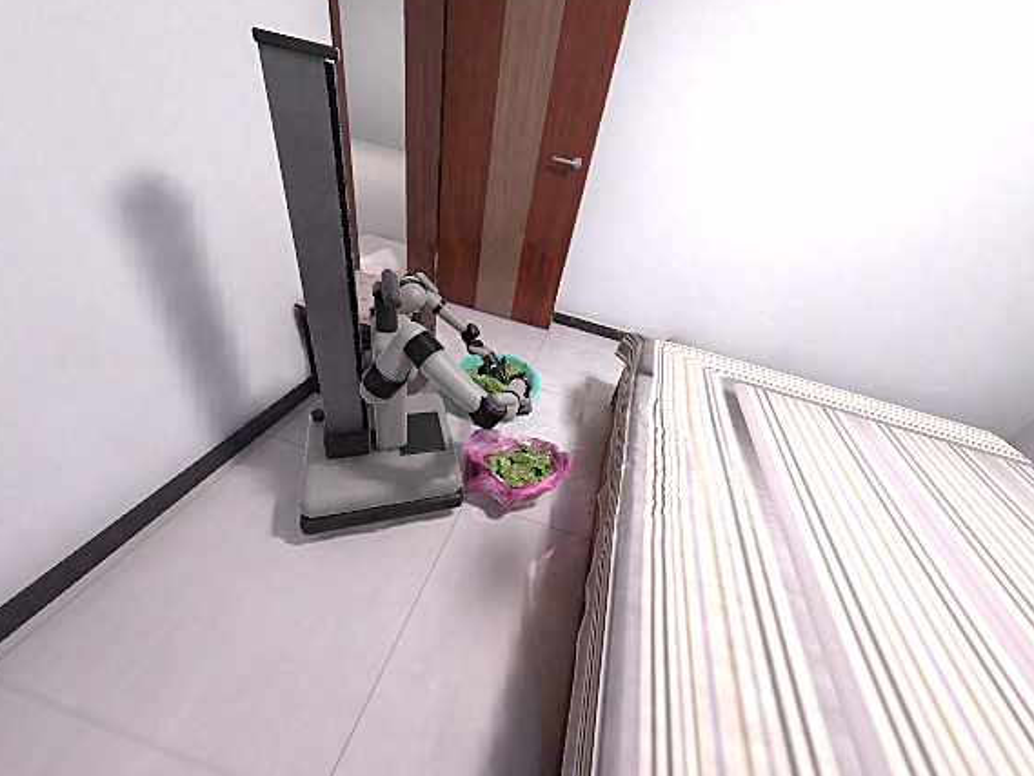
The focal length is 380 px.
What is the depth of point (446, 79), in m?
1.959
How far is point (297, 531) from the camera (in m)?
1.216
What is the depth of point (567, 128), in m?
1.954
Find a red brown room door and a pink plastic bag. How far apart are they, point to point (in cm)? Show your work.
Red brown room door: at (511, 133), depth ~ 202.5 cm
Pink plastic bag: at (480, 458), depth ~ 140.3 cm
Difference across the image ~ 159.1 cm
Depth difference = 202.5 - 140.3 = 62.2 cm
Distance = sqrt(difference across the image**2 + depth difference**2) = sqrt(159.1**2 + 62.2**2) = 170.8 cm
